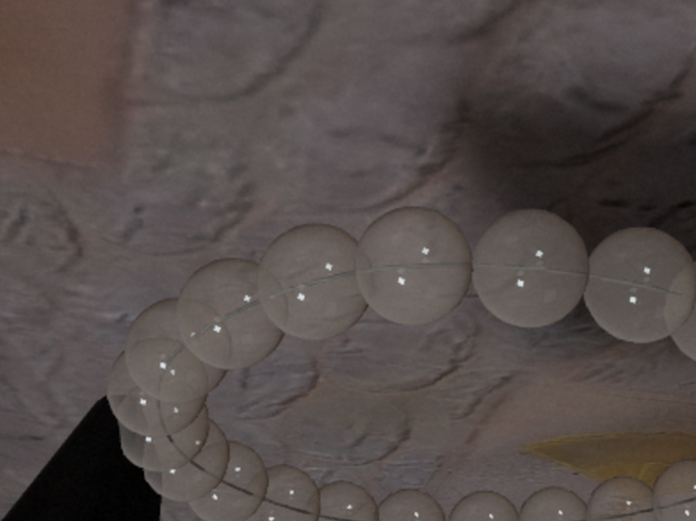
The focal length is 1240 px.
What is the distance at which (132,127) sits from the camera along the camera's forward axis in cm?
18.9

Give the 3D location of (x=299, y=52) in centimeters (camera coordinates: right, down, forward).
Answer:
(-0.7, -2.9, 17.1)

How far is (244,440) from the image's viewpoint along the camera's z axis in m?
0.30

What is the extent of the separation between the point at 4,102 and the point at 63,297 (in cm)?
6.2

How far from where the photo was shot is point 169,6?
16.4 centimetres

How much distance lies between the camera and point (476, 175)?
195mm

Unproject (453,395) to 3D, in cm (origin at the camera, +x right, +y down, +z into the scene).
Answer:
(2.3, 3.0, 27.3)

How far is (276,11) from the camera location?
0.537ft

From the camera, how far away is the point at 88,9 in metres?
0.17

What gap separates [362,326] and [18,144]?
0.08 meters

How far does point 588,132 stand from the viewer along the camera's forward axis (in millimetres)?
183

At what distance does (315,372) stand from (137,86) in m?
0.10

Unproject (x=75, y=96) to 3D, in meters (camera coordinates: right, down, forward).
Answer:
(-0.039, -0.024, 0.183)

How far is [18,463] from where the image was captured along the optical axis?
1.045ft

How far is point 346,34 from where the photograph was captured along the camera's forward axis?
16.7 centimetres
